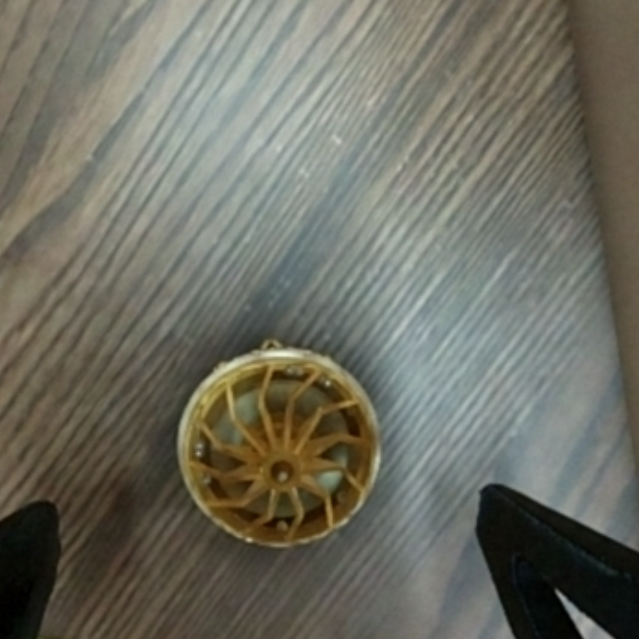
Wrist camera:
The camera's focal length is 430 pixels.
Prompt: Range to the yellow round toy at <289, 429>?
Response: 97 mm

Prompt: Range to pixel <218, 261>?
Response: 125 mm

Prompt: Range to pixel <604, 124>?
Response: 126 mm

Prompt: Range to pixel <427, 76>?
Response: 128 mm

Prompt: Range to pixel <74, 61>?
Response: 117 mm

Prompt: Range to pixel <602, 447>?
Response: 141 mm

